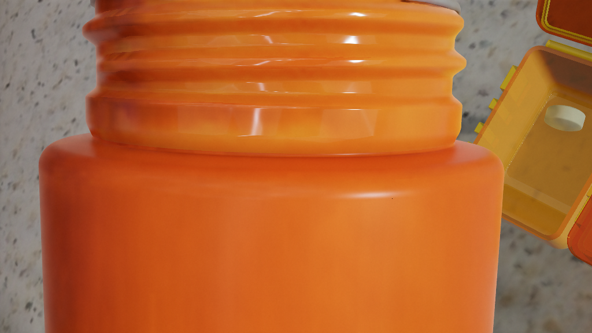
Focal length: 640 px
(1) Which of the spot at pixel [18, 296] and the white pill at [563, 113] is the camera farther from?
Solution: I'd go with the spot at pixel [18, 296].
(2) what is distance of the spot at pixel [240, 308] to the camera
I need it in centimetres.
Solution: The spot at pixel [240, 308] sits about 5.1 centimetres away.
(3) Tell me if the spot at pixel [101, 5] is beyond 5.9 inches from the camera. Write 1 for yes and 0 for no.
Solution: 0
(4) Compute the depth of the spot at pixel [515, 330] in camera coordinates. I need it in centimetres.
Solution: 14.8 centimetres, roughly.
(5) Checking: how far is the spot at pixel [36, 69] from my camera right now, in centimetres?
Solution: Estimated at 28.3 centimetres.
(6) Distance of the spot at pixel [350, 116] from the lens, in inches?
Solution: About 2.2 inches.
